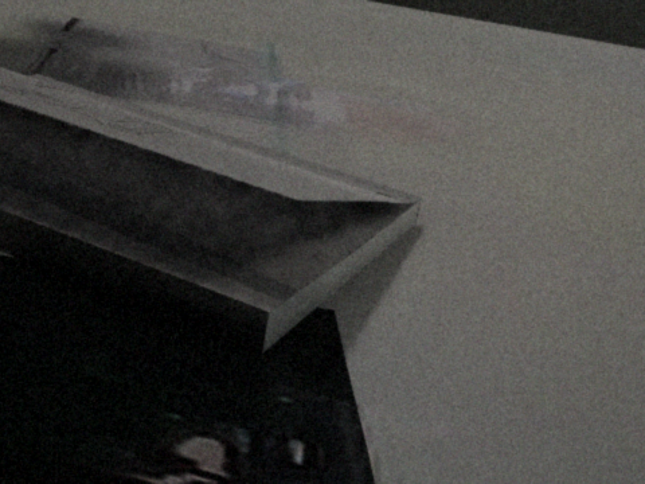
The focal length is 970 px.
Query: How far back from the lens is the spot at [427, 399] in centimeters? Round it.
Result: 30 cm
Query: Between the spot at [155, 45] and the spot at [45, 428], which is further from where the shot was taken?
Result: the spot at [155, 45]
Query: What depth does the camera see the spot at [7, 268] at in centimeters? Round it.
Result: 33 cm
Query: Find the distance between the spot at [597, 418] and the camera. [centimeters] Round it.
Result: 31 cm
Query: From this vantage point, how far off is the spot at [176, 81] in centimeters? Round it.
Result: 59 cm
